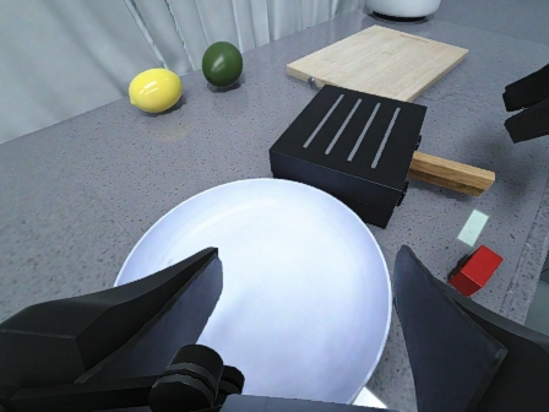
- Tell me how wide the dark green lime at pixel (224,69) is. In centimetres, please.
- Approximately 6.9cm.
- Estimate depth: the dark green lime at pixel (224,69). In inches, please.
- Somewhere near 16.4in.
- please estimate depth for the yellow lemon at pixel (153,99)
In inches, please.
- It's 14.8in away.
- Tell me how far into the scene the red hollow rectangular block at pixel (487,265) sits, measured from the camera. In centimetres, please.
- About 22.1cm.
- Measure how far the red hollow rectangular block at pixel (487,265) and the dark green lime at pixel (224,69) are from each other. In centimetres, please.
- Straight line: 45.3cm.
